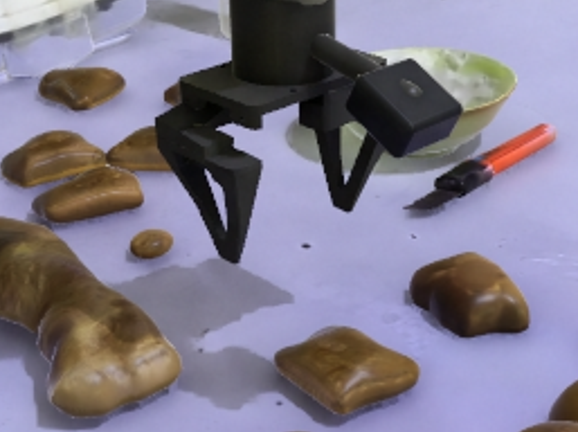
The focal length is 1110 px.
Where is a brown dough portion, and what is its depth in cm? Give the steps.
Position in the image: (498, 302)
Edge pixels: (411, 298), (521, 291)
Apparent size = sqrt((521 - 411)^2 + (298 - 291)^2) = 110 px
Real size: about 7.0 cm
Distance from the camera = focal length * real size / apparent size = 1110 * 7.0 / 110 = 70.6 cm
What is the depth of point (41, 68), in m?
1.119
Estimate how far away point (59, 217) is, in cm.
81.4
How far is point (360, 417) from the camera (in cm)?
61.0
